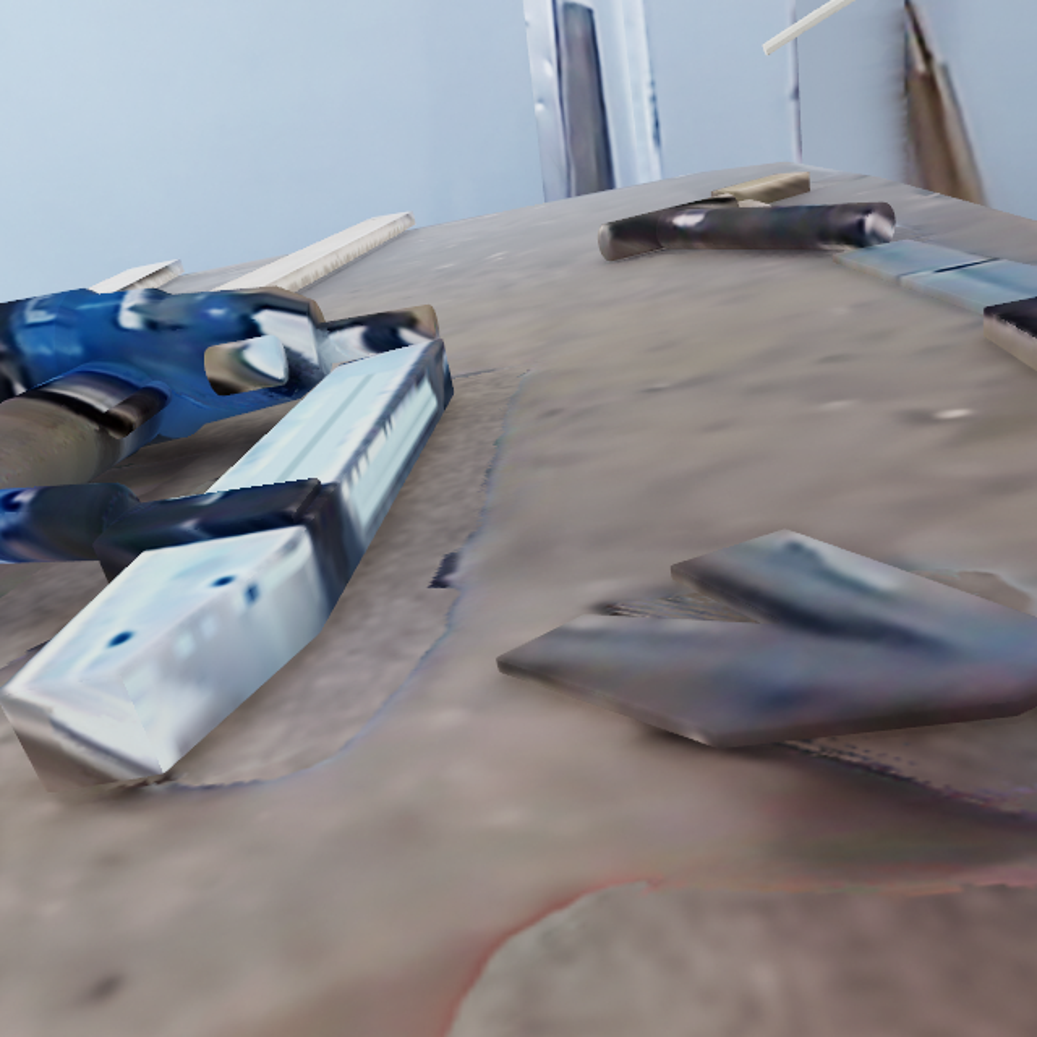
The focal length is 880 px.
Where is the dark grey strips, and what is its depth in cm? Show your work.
Position in the image: (913, 645)
Opposite edges: (497, 666), (1017, 609)
Span in pixels = √((1017 − 497)² + (666 − 609)²) = 523 px
Actual span ≈ 12.9 cm
Distance from the camera = focal length × actual span ÷ span in pixels = 880 × 12.9 ÷ 523 = 21.7 cm
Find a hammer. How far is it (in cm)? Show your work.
Position in the image: (715, 213)
Opposite edges: (599, 229), (895, 217)
Span in pixels = √((895 − 599)² + (229 − 217)²) = 296 px
Actual span ≈ 23.9 cm
Distance from the camera = focal length × actual span ÷ span in pixels = 880 × 23.9 ÷ 296 = 71.1 cm
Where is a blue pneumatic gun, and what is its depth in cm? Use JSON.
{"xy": [313, 485], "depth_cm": 28.6}
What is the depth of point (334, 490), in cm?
29.2
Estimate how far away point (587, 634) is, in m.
0.24
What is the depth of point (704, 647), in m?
0.22
